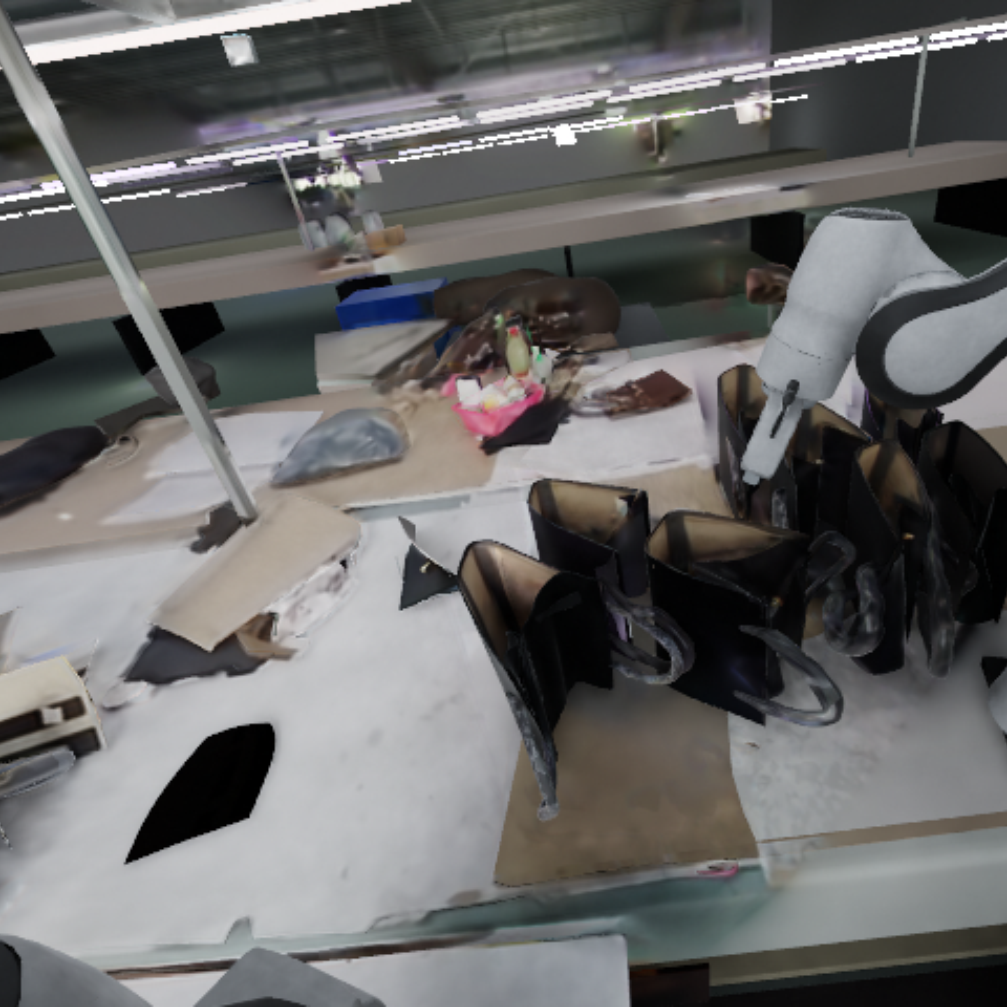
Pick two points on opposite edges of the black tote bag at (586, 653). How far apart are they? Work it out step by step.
Real size ~ 20.5 cm
Edge pixels: (501, 683), (660, 628)
Size in pixels = sqrt((660 - 501)**2 + (683 - 628)**2) = 168 px
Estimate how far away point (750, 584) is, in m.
0.765
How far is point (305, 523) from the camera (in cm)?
138.9
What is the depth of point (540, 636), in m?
0.753
